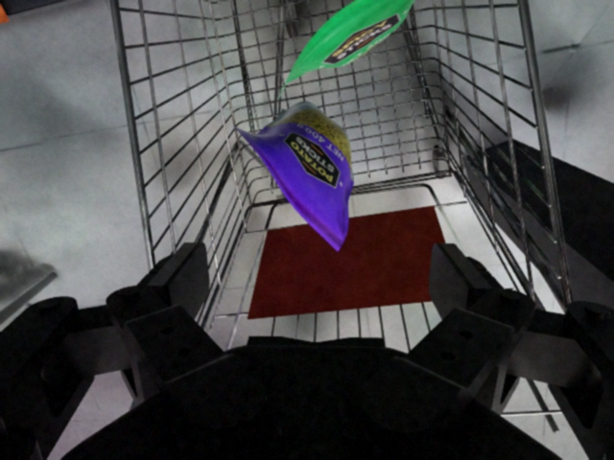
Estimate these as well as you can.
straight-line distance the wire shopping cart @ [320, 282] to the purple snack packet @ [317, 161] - 17cm.
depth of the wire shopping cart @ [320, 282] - 55cm.
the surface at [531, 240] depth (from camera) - 39cm.
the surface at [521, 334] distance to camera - 9cm.
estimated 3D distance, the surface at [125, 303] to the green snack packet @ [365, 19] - 38cm.
